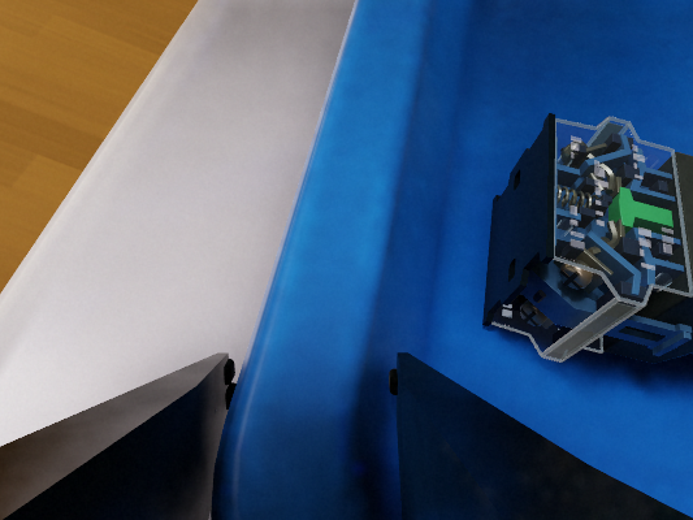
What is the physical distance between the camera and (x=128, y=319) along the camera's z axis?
9.6cm

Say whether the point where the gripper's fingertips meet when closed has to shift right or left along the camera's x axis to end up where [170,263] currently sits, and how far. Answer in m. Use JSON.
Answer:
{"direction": "left", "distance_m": 0.027}

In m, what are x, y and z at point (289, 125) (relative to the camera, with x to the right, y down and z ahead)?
(-0.013, -0.030, 0.123)

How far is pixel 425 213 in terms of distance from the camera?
103mm

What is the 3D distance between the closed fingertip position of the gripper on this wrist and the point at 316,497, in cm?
1.9

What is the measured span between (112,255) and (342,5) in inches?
3.52

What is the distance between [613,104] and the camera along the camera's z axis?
14.7 cm

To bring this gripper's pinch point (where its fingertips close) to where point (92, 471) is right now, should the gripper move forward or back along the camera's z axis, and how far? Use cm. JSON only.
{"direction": "back", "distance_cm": 3.5}

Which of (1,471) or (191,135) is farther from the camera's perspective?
(191,135)

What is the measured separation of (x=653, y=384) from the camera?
109mm

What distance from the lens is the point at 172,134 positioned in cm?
11.5

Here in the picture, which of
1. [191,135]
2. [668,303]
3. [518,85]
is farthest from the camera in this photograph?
[518,85]

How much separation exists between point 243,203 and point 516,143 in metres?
0.07

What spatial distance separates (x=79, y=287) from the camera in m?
0.10

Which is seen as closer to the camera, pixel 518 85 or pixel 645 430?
pixel 645 430

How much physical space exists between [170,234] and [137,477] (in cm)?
5.9

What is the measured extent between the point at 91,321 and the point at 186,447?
0.136ft

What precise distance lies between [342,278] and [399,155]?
1.02 inches

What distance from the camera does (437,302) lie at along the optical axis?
0.348ft

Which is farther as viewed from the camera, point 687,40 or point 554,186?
point 687,40

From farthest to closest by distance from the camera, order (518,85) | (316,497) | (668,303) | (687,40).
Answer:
(687,40)
(518,85)
(668,303)
(316,497)

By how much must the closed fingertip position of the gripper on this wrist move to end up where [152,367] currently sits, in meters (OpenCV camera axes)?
(-0.027, -0.002, 0.012)

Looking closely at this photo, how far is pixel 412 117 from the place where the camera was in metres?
0.10

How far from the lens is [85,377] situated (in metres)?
0.09

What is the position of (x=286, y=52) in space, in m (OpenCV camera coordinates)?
(-0.014, -0.049, 0.133)

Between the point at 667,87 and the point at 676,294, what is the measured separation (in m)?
0.10

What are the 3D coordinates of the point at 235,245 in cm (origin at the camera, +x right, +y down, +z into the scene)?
(-2.1, -0.3, 10.7)
